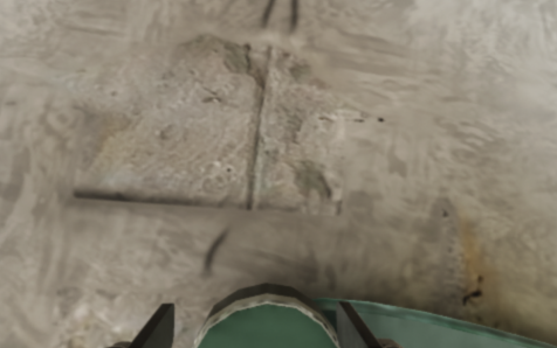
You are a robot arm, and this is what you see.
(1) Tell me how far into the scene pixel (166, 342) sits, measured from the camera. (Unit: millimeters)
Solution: 115 mm
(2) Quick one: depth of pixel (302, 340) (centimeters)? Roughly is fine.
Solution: 13 cm
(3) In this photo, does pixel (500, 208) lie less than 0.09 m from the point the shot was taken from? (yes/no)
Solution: no
